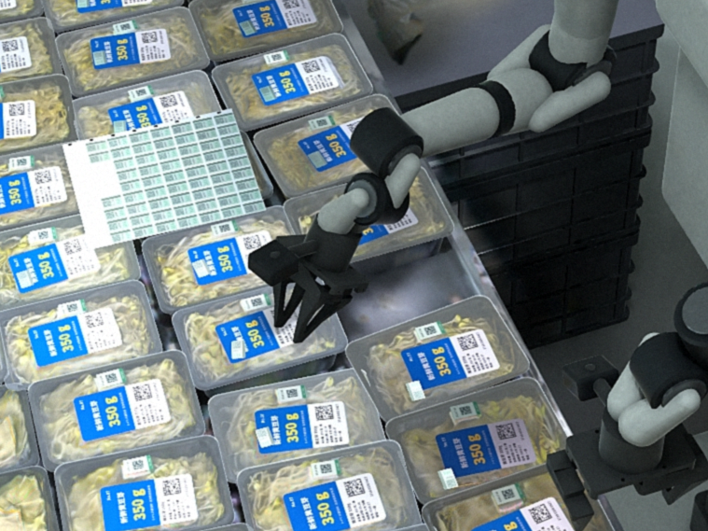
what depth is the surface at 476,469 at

Roughly 2.25 m

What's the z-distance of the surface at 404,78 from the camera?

Roughly 2.91 m

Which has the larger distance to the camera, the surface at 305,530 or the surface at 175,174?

The surface at 175,174

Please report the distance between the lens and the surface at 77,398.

Roughly 2.33 m

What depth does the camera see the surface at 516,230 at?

Roughly 3.20 m

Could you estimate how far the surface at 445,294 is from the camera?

Roughly 2.49 m

